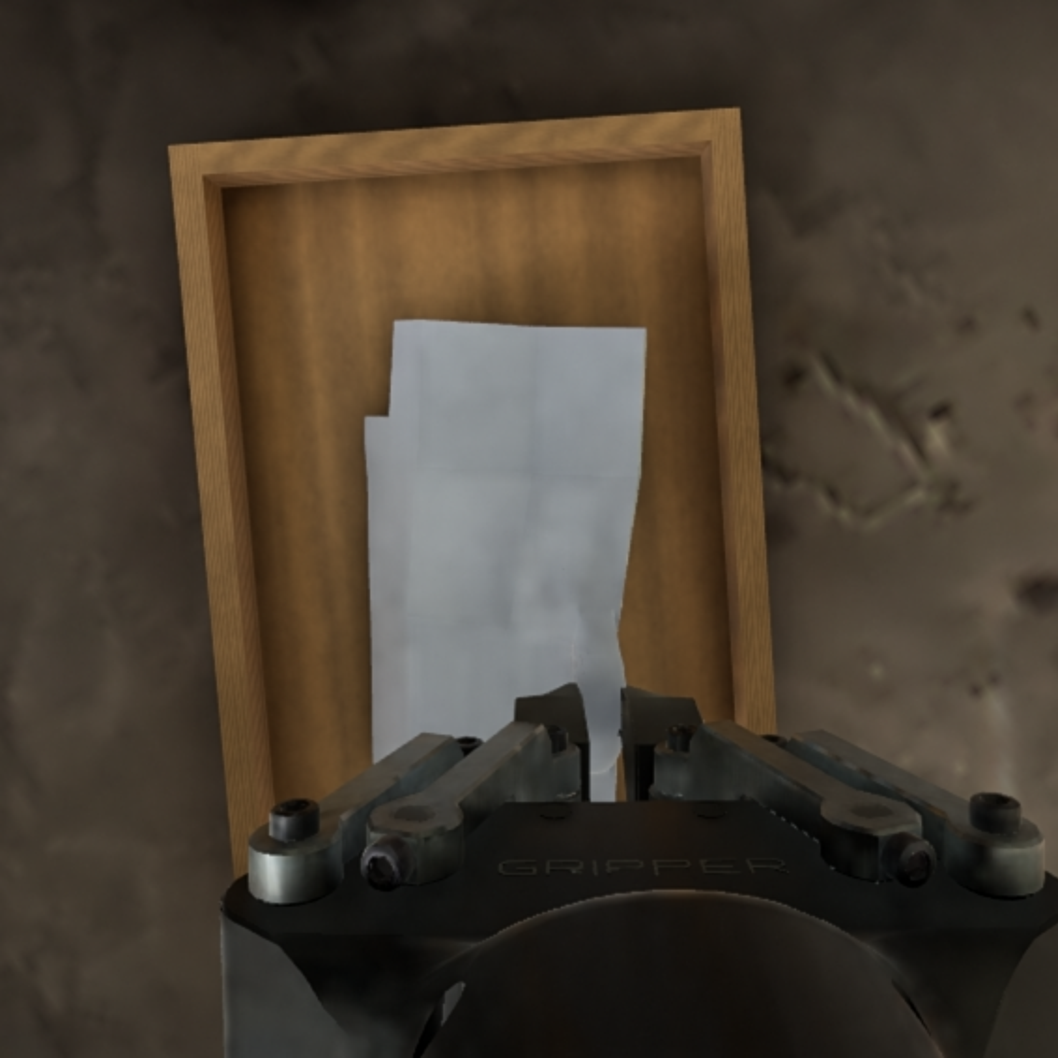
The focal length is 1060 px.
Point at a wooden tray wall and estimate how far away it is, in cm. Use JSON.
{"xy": [679, 139], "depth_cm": 27.9}
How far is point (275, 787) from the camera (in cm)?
30.3
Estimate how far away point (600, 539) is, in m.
0.245
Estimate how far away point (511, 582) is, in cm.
25.7
